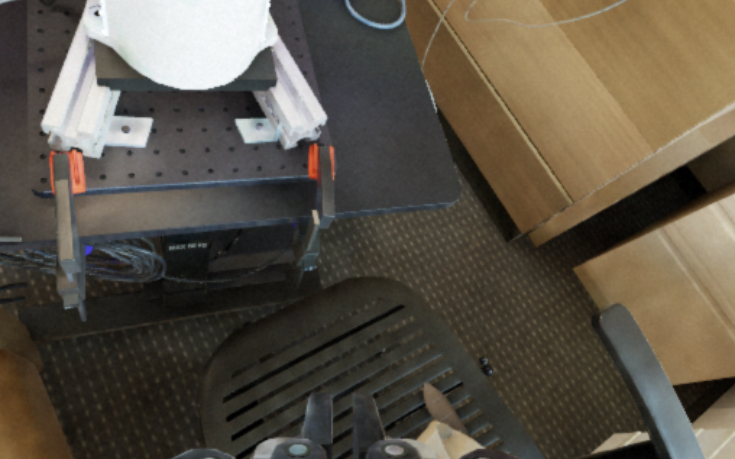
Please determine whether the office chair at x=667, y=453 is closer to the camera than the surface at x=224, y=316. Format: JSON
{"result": true}
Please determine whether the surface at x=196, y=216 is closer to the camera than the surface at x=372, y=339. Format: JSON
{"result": true}
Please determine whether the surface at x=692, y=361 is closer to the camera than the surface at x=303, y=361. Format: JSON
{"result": false}
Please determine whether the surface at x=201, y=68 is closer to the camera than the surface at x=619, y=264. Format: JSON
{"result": true}
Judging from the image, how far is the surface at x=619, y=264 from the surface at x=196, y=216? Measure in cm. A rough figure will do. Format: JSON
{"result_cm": 123}
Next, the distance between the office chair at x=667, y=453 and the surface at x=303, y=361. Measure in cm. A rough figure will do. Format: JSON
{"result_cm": 47}
